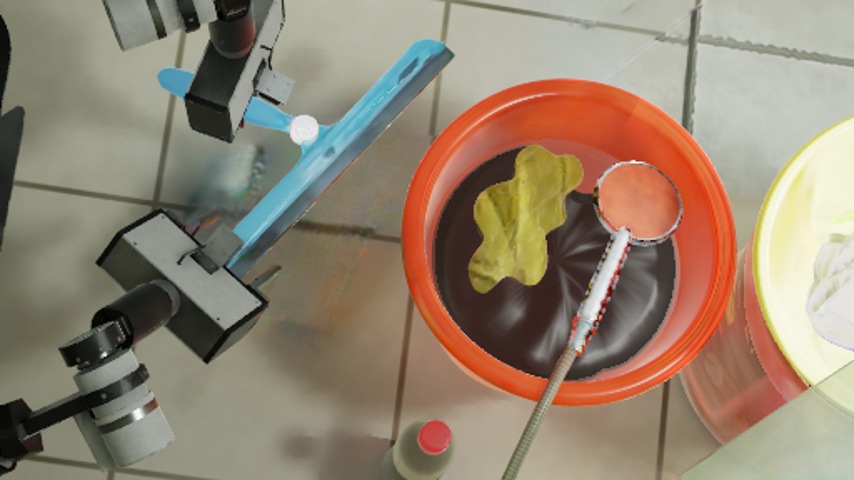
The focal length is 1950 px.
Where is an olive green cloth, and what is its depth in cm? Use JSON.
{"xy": [506, 230], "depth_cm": 199.4}
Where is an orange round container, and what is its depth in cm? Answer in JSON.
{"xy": [569, 115], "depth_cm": 201.7}
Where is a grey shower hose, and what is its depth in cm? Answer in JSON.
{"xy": [527, 434], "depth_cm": 186.7}
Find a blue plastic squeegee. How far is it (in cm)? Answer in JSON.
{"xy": [306, 180], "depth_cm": 198.8}
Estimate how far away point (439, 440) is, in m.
1.93
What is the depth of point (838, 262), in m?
1.89
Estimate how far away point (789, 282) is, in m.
1.92
